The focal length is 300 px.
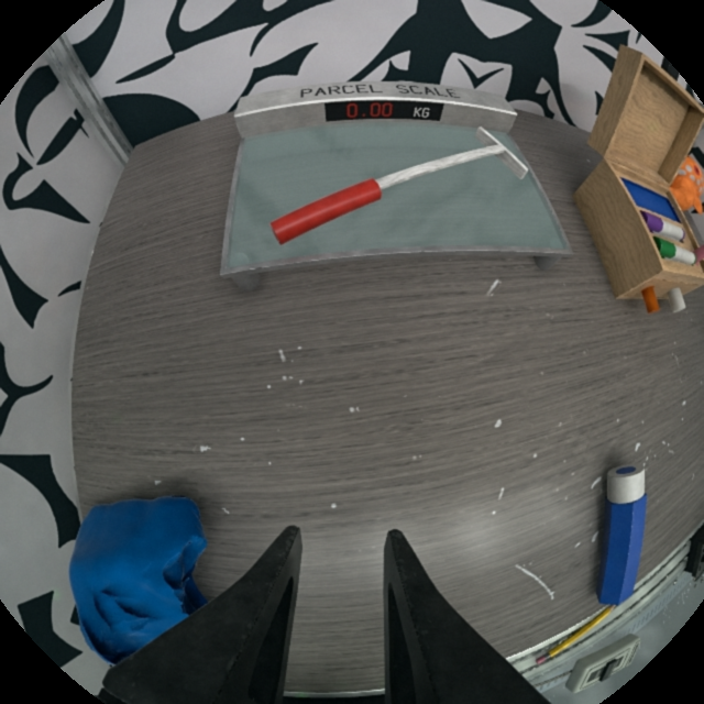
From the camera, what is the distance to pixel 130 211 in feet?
0.871

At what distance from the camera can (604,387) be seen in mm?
215

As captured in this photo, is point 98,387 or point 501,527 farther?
point 98,387

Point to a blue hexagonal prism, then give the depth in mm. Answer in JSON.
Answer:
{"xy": [623, 518], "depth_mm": 156}

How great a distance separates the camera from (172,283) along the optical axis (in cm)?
24.0

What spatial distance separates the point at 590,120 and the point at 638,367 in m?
0.515

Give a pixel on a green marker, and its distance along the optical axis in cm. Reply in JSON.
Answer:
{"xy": [671, 251], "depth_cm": 16.5}

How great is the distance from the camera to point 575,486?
195 mm

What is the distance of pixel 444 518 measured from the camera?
0.195m

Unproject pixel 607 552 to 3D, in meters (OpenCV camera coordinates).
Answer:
(0.243, 0.190, 0.158)

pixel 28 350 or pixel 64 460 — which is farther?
pixel 64 460

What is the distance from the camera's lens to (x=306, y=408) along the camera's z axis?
0.215m

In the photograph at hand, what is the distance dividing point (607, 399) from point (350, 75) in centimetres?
53.0

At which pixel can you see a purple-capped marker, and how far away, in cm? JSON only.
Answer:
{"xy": [653, 220], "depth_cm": 17.0}

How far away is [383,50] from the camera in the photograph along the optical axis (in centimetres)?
26.1

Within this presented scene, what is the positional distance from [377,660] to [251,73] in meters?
0.705

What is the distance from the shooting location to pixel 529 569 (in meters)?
0.179

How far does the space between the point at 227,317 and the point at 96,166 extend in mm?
409

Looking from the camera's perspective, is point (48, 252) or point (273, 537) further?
point (48, 252)

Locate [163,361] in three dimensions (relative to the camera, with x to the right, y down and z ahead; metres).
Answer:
(-0.165, 0.008, 0.223)

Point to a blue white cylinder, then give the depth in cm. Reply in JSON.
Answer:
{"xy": [629, 482], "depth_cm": 16.0}
